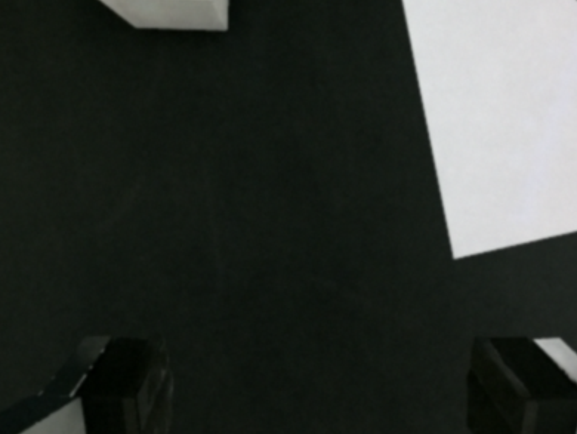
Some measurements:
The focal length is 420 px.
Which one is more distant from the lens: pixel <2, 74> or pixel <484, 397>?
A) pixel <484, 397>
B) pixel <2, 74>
B
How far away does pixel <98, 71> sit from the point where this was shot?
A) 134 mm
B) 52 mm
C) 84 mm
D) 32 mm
A
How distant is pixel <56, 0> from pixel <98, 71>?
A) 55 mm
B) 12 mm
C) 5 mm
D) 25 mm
D
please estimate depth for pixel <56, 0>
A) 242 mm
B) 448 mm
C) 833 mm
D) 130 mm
D
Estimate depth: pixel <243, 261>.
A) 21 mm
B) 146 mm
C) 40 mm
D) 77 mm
B
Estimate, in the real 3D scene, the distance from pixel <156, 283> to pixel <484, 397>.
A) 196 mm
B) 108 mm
B
